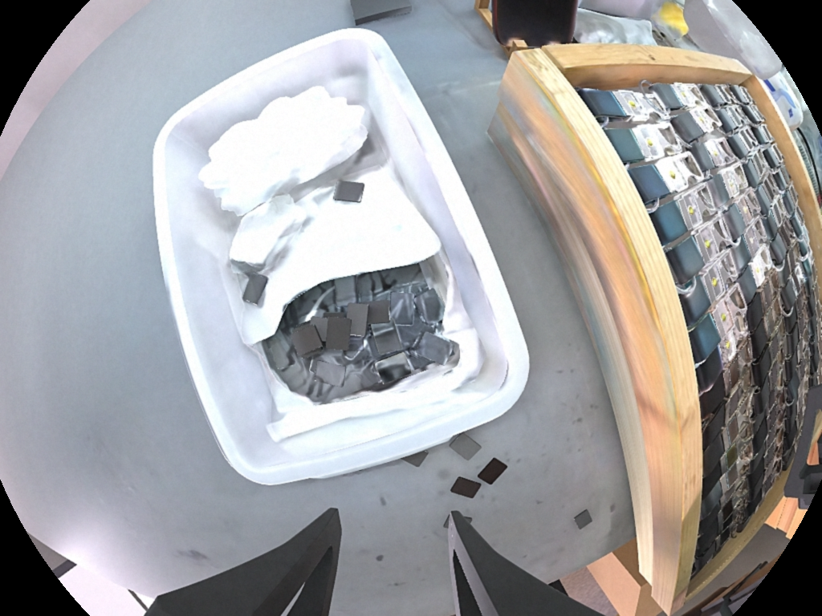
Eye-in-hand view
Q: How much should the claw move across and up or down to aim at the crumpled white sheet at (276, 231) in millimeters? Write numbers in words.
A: left: seventy-five millimetres, up: one hundred sixteen millimetres
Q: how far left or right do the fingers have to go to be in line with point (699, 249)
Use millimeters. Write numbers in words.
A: right: one hundred eighty millimetres
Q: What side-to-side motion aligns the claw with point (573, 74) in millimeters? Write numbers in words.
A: right: ninety-three millimetres
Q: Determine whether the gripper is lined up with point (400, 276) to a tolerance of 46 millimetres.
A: nope
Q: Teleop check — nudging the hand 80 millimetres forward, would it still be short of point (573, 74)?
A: nope
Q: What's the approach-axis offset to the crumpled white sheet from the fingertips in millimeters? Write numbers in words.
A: ninety-one millimetres
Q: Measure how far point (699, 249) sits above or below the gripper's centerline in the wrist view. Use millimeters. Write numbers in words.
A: up: one hundred ten millimetres
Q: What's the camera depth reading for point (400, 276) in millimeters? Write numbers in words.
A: one hundred eighty millimetres
